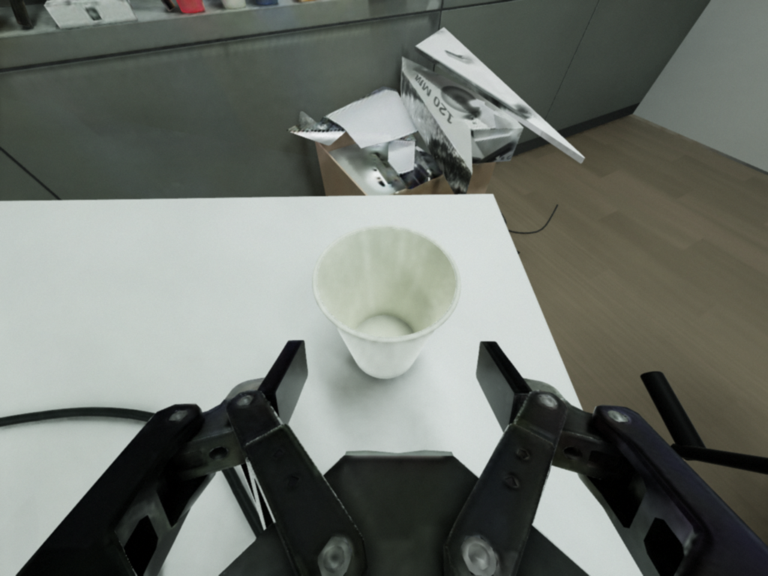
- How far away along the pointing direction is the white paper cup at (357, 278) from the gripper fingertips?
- Estimated 3.1 in.
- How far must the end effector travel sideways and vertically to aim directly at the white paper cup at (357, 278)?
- Adjust 1.0 in to the left and 0.5 in up.
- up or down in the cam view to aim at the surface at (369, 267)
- Should be up.
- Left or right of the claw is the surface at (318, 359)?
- It's left for the surface at (318, 359).
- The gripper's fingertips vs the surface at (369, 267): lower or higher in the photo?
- In the photo, the gripper's fingertips appear lower than the surface at (369, 267).
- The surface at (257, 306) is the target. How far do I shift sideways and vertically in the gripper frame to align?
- The in-plane displacement from the gripper axis to the surface at (257, 306) amounts to 5.2 in to the left and 1.3 in down.
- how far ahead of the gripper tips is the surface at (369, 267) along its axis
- About 3.1 in, forward only.
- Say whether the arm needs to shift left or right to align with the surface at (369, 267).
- The surface at (369, 267)? left.
